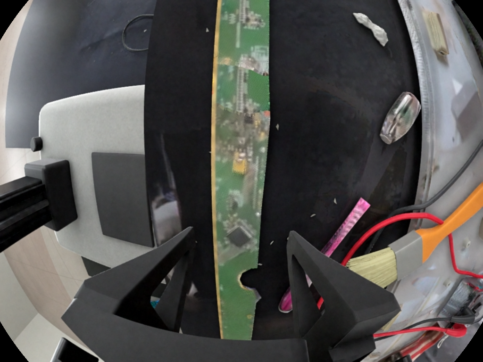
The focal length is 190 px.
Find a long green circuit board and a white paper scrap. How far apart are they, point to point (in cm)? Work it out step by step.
Long green circuit board: pixel (245, 101), depth ≈ 10.5 cm
White paper scrap: pixel (375, 28), depth ≈ 8.3 cm
Offset in the image plane ≈ 11.3 cm
Depth offset = 10.5 - 8.3 = 2.2 cm
Distance = √(offset in the image plane² + depth offset²) = √(11.3² + 2.2²) = 11.5 cm
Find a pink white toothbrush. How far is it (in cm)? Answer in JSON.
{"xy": [353, 220], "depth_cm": 11.1}
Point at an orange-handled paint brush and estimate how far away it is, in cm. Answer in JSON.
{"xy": [387, 269], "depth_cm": 9.4}
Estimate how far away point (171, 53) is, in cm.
9.9
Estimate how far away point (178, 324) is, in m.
0.080
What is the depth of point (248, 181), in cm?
11.7
